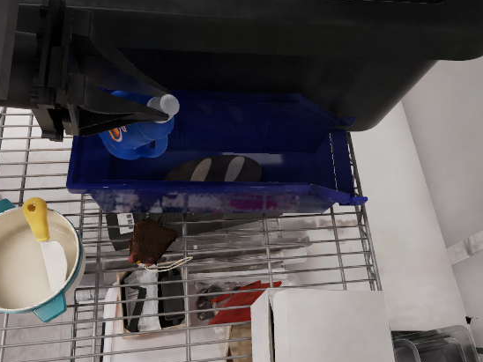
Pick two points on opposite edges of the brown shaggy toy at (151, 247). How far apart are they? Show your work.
Physical span ≈ 7.7 cm
Edge pixels: (128, 261), (177, 232)
Span in the image = √((177 − 128)² + (261 − 232)²) = 57 px
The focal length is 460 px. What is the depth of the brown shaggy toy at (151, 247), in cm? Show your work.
Distance from the camera = focal length × physical span / span in the image = 460 × 7.7 / 57 = 62.1 cm
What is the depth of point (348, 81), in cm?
59.5
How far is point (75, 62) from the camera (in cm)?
36.6
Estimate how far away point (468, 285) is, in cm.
139.6
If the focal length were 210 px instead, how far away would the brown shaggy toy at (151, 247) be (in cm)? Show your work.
Distance from the camera = focal length × physical span / span in the image = 210 × 7.7 / 57 = 28.4 cm
